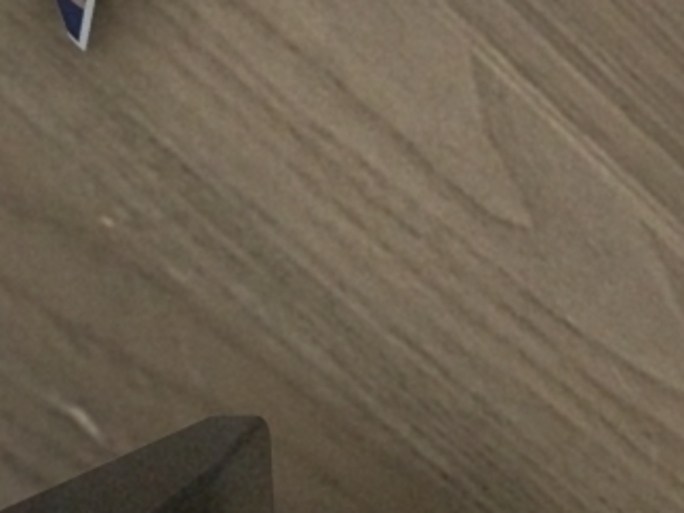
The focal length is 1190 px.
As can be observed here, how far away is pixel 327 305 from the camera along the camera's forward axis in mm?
239

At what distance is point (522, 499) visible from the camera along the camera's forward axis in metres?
0.247

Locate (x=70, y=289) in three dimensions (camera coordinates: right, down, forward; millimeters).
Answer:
(-48, 5, 223)

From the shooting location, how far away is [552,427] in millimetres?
253

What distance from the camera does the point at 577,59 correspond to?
27.3cm

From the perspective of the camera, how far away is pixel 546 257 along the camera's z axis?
26.0cm

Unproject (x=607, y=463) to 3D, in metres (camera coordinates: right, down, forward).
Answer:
(0.057, 0.045, 0.256)

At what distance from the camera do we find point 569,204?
265 millimetres

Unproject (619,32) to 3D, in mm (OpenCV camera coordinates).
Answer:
(67, -54, 279)

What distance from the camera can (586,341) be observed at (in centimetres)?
26.0

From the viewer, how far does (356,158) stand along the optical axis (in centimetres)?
24.7

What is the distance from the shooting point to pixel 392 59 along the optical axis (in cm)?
25.5
